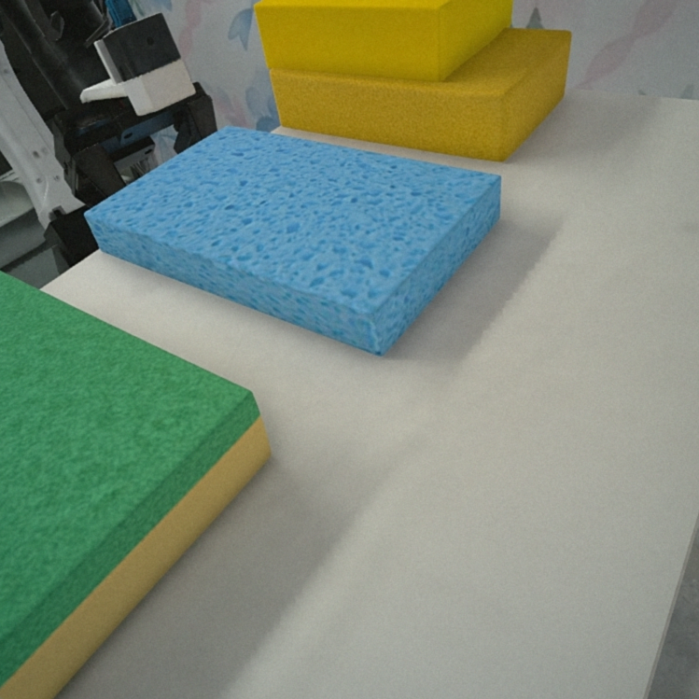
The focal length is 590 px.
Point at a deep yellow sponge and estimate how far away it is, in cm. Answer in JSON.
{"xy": [508, 100], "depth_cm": 20.7}
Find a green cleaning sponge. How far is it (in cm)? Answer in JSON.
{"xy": [20, 435], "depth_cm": 12.4}
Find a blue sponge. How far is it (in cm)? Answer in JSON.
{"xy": [351, 230], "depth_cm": 17.3}
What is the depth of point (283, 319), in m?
0.171
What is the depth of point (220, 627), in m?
0.110
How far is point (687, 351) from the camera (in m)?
0.143
